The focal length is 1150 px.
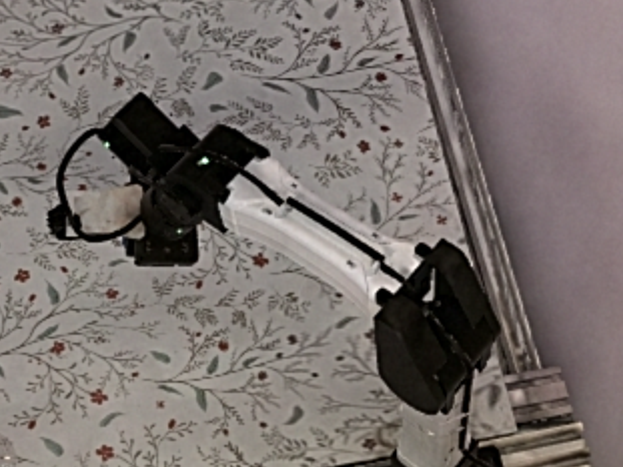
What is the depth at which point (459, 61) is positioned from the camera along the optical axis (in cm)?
159.8

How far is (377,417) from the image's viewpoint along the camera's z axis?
133.2 centimetres

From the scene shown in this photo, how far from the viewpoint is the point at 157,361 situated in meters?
1.31

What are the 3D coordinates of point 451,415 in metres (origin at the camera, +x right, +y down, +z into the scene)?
(0.125, 0.163, 1.027)

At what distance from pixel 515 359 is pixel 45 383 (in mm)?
576

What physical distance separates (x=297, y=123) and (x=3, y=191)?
37.4 cm

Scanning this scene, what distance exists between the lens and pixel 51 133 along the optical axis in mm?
1396

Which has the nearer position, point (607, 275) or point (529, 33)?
point (607, 275)

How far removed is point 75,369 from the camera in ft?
4.24

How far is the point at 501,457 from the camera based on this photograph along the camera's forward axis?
4.388 ft

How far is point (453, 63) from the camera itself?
162.1cm

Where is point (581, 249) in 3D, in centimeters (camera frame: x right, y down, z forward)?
(30.6, 1.8, 130.7)

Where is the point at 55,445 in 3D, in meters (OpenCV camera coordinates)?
(-0.283, 0.234, 1.257)

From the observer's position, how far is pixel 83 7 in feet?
4.82

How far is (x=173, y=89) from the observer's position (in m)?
1.45

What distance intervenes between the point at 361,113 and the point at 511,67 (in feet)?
0.65

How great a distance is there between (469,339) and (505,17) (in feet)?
1.99

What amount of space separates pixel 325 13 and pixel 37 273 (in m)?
0.52

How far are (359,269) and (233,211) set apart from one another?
0.412 feet
